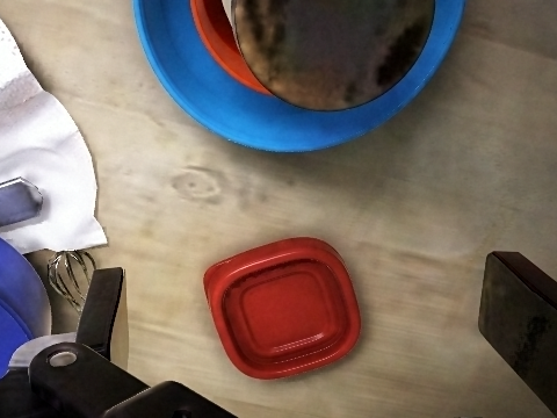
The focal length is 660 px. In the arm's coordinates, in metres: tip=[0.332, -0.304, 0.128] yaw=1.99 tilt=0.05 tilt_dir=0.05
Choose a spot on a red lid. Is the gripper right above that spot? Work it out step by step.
Red lid: at (288, 287)
Going straight down, the gripper lands at: (246, 140)
Offset right in the picture ≈ 0.019 m
Offset up in the picture ≈ -0.070 m
Picture right, in the arm's axes = (cos(yaw), sin(yaw)) = (cos(1.99), sin(1.99)) = (-0.407, 0.913)
Picture up, in the arm's axes = (-sin(yaw), cos(yaw)) = (-0.913, -0.407)
Move = offset right × picture right + offset up × picture up = 0.019 × (-0.407, 0.913) + (-0.070) × (-0.913, -0.407) = (0.056, 0.046) m
Goal = tip + move = (0.332, -0.304) + (0.056, 0.046) = (0.388, -0.258) m
Distance to move = √(0.056² + 0.046²) = 0.072 m
Lined up (within 0.02 m)? 0.072 ≥ 0.02, so no
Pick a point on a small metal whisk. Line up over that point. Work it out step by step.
Small metal whisk: at (58, 258)
Going straight down, the gripper lands at: (246, 140)
Offset right in the picture ≈ -0.086 m
Offset up in the picture ≈ -0.050 m
Picture right, in the arm's axes = (cos(yaw), sin(yaw)) = (cos(1.99), sin(1.99)) = (-0.407, 0.913)
Picture up, in the arm's axes = (-sin(yaw), cos(yaw)) = (-0.913, -0.407)
Move = offset right × picture right + offset up × picture up = -0.086 × (-0.407, 0.913) + (-0.050) × (-0.913, -0.407) = (0.081, -0.058) m
Goal = tip + move = (0.332, -0.304) + (0.081, -0.058) = (0.413, -0.362) m
Distance to move = √(0.081² + (-0.058)²) = 0.100 m
Already lined up (within 0.02 m)? 0.100 ≥ 0.02, so no
